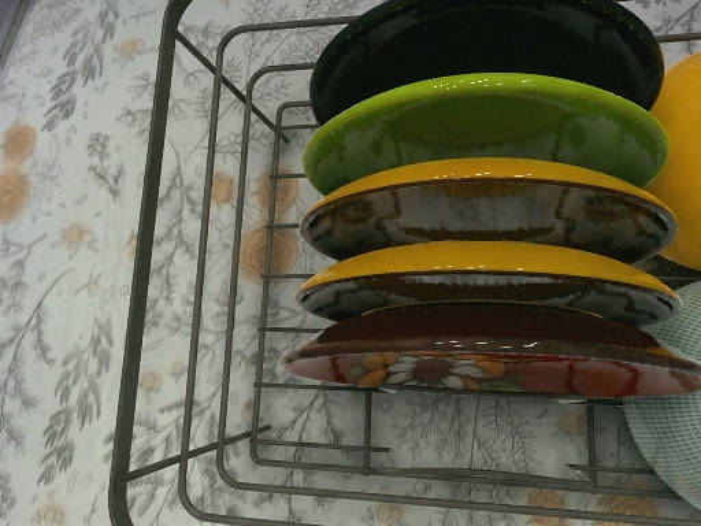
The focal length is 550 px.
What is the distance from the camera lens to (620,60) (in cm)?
22.5

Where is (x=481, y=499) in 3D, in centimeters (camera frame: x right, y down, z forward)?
(6.9, 12.5, 29.1)

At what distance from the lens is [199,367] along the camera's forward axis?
336 mm

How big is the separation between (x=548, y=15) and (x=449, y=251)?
107 millimetres

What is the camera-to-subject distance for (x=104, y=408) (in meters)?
0.34

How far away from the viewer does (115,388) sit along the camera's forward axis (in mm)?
345

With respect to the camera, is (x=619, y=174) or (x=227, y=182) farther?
(x=227, y=182)

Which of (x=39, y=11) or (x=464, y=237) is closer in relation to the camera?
(x=464, y=237)

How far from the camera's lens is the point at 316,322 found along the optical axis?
0.33 m

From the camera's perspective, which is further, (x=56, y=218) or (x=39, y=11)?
(x=39, y=11)

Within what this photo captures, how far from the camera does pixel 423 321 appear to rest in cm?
16.3

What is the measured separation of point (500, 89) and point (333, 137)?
7.6 centimetres

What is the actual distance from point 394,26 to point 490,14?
37mm

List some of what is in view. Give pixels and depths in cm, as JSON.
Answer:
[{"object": "dish rack", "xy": [122, 415], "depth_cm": 21.5}]

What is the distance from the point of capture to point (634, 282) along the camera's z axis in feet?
0.55

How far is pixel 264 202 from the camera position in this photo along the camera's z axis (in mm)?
349

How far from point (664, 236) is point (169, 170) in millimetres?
292

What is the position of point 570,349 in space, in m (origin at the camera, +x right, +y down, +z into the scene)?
(0.057, 0.023, 0.144)
